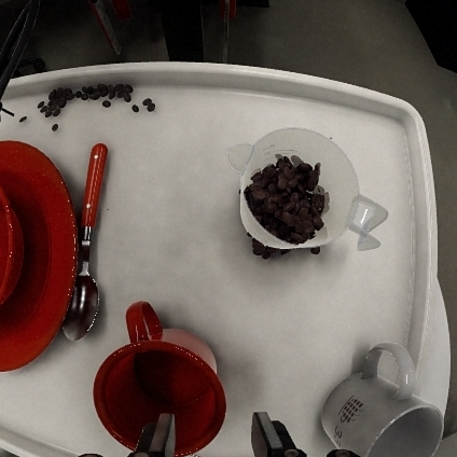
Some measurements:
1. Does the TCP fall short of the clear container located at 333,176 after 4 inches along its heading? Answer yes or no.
no
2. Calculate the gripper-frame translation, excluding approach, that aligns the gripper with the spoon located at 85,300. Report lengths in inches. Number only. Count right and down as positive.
-4.6, -2.1
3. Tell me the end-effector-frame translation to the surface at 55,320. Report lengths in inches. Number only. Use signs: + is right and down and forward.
-5.5, -1.3, 4.0
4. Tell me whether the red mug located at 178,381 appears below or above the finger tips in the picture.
above
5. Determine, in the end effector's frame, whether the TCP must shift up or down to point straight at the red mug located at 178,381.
down
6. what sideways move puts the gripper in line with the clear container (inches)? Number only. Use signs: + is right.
3.8
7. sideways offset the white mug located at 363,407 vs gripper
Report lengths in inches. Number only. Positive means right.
4.8
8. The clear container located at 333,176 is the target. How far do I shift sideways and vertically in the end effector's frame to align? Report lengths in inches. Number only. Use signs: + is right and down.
3.8, -6.0
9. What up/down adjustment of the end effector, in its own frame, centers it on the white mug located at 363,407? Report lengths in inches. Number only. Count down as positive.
1.2
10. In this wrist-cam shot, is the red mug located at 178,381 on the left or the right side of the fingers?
left
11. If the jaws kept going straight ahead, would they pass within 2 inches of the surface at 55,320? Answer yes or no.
no
